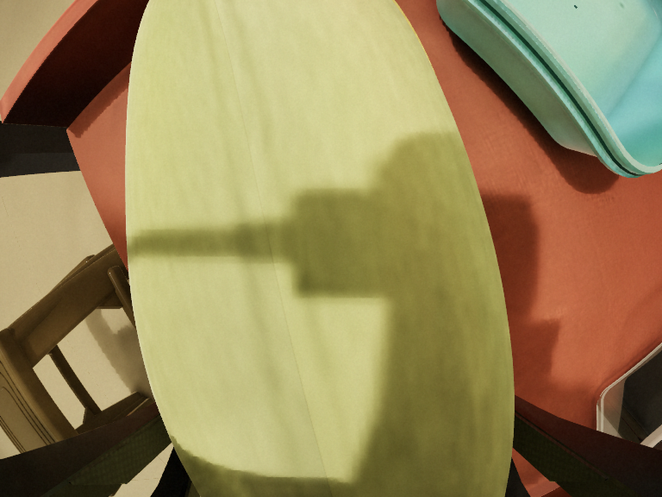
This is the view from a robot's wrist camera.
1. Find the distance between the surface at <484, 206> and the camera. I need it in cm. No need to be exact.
13cm
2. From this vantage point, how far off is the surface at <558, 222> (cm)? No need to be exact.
13cm
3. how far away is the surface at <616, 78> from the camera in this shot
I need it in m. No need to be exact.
0.11m
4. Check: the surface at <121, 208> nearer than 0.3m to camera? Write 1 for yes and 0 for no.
1
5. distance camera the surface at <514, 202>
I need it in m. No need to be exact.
0.13m
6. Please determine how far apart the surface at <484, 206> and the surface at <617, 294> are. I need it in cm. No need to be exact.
11cm
